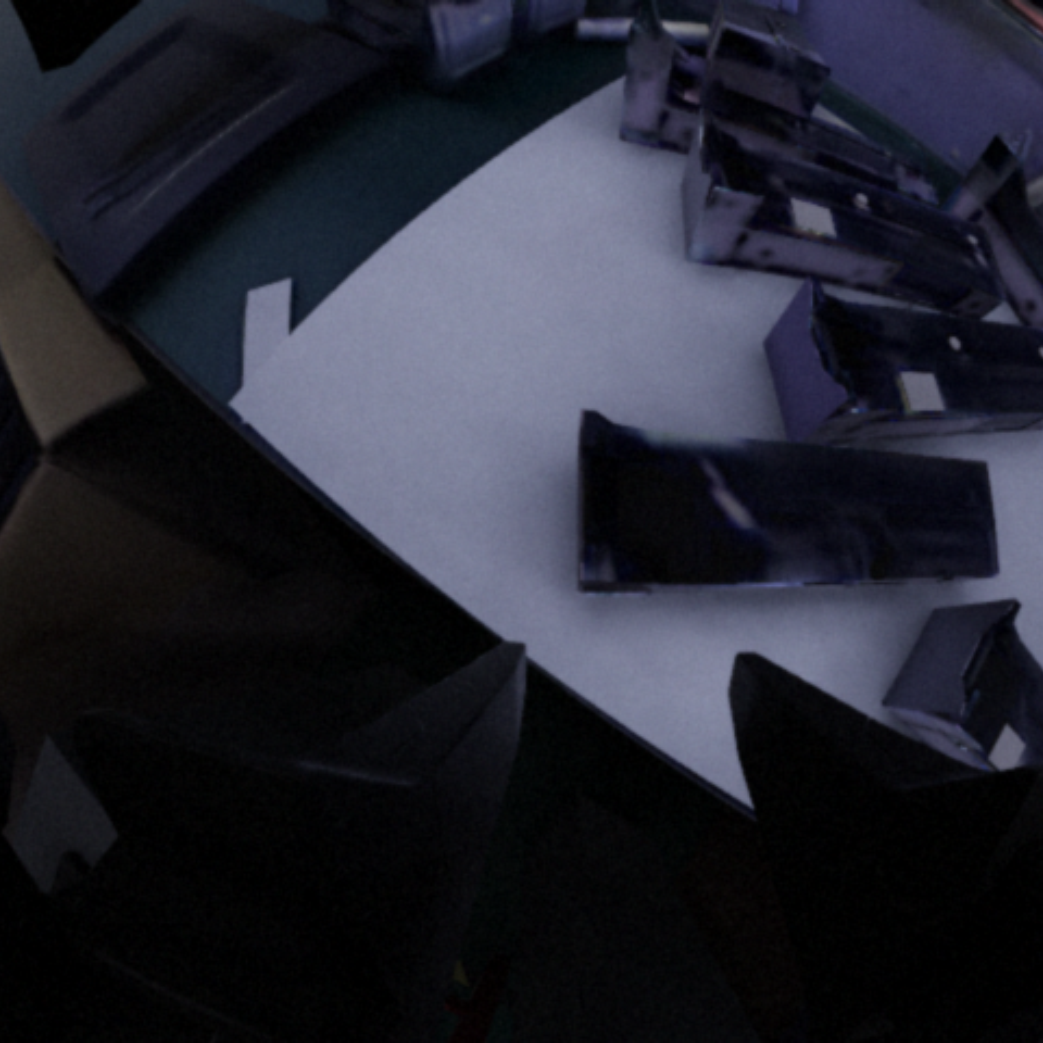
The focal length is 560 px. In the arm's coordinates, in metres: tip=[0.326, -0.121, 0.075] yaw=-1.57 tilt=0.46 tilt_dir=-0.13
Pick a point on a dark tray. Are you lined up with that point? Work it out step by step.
Dark tray: at (105, 207)
Where the gripper would land: (597, 653)
Error right in the image ≈ -0.265 m
Error up in the image ≈ 0.183 m
Image right, in the arm's axes = (cos(yaw), sin(yaw)) = (cos(-1.57), sin(-1.57)) = (0.001, -1.000)
Image up, in the arm's axes = (-sin(yaw), cos(yaw)) = (1.000, 0.001)
Move = error right * image right + error up * image up = -0.265 * (0.001, -1.000) + 0.183 * (1.000, 0.001) = (0.183, 0.265) m
Target = tip + move = (0.326, -0.121) + (0.183, 0.265) = (0.509, 0.144) m
Length of the move = sqrt(0.183^2 + 0.265^2) = 0.322 m
Lined up (within 0.02 m)? 0.322 >= 0.02, so no
